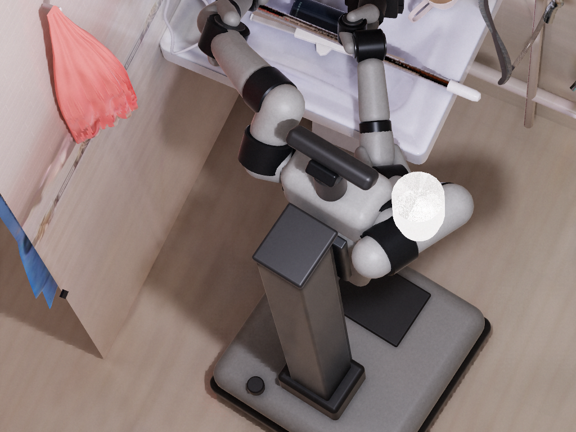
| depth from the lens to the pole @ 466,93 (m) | 4.45 |
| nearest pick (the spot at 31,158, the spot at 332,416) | spot at 31,158 |
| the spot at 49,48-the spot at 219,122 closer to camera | spot at 49,48 |
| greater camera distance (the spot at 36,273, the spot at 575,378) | spot at 575,378 |
